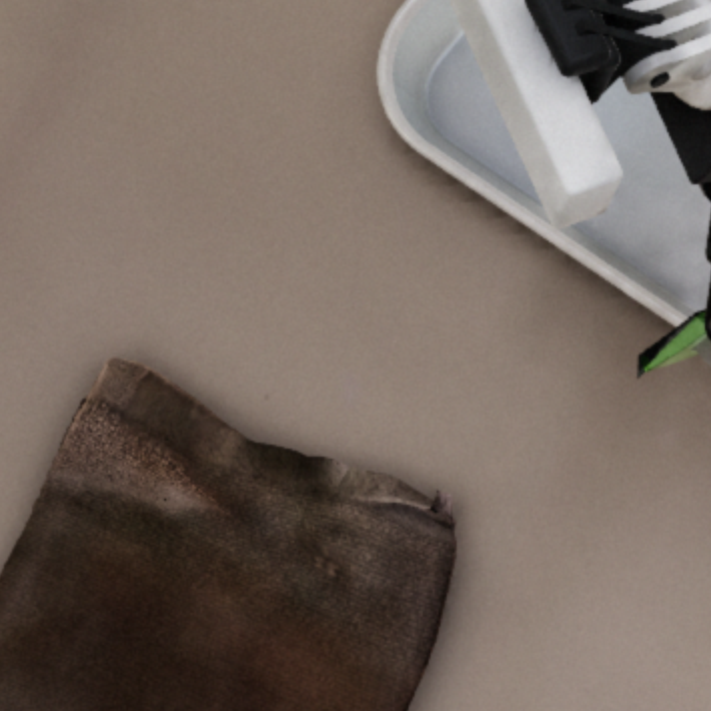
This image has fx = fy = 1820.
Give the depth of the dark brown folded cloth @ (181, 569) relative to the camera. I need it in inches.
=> about 28.1 inches
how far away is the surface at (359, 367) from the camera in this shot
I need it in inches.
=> about 29.2 inches
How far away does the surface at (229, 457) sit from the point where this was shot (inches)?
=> about 28.4 inches
